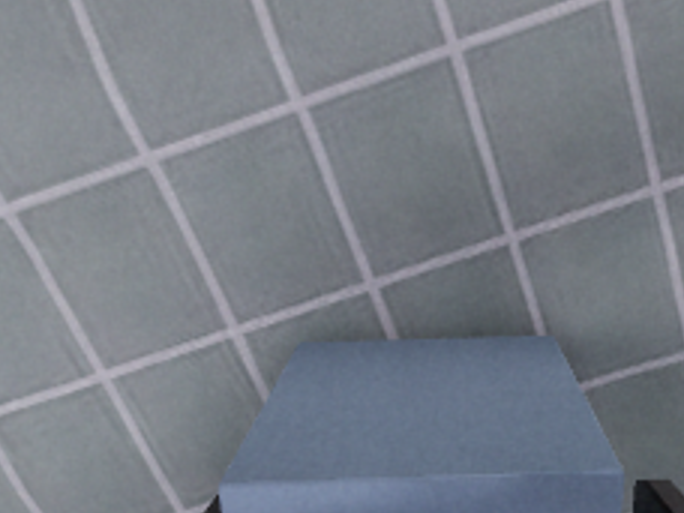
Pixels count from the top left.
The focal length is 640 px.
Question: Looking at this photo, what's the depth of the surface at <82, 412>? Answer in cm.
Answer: Roughly 19 centimetres.

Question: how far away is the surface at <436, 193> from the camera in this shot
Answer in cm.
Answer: 17 centimetres.

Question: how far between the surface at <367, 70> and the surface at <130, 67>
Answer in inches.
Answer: ~2 inches

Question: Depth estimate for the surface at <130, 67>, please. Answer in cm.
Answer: 17 centimetres or so.

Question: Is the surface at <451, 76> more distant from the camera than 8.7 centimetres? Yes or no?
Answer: Yes

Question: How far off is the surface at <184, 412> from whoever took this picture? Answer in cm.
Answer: 19 centimetres.

